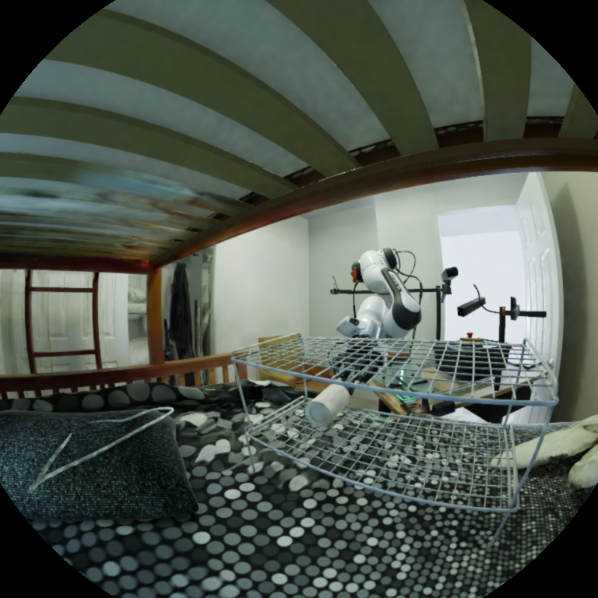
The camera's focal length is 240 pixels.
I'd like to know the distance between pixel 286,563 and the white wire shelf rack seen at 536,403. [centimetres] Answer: 43.3 centimeters
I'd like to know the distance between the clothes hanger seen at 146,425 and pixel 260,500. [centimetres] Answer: 34.0 centimeters
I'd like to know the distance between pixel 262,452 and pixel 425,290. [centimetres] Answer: 145.8 centimeters
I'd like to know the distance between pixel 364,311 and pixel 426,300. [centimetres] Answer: 159.0 centimeters
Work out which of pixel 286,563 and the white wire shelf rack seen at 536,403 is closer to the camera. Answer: the white wire shelf rack seen at 536,403
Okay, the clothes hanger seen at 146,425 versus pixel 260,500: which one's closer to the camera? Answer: pixel 260,500
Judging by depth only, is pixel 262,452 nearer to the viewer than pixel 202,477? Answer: no
